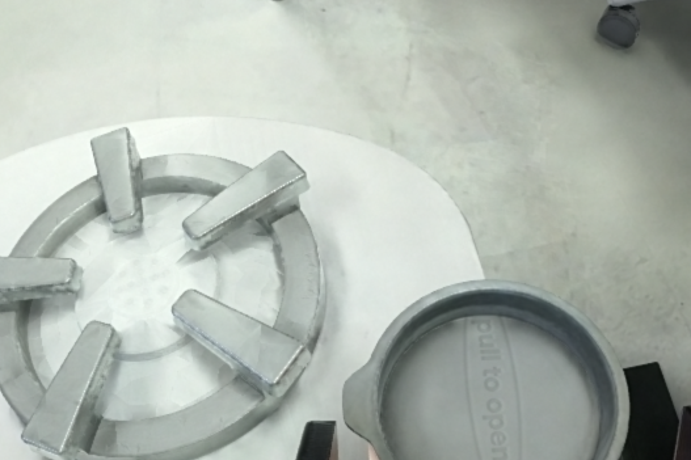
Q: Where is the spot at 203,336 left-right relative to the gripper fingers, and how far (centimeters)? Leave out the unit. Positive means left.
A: 8.8
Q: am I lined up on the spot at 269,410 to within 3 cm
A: nope
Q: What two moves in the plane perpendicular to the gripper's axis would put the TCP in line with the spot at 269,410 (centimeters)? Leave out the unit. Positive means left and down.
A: (6.8, 1.5)
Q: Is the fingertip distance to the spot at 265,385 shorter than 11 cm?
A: yep
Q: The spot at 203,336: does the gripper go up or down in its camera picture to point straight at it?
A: up
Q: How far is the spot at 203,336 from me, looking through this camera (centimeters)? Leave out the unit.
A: 20.3
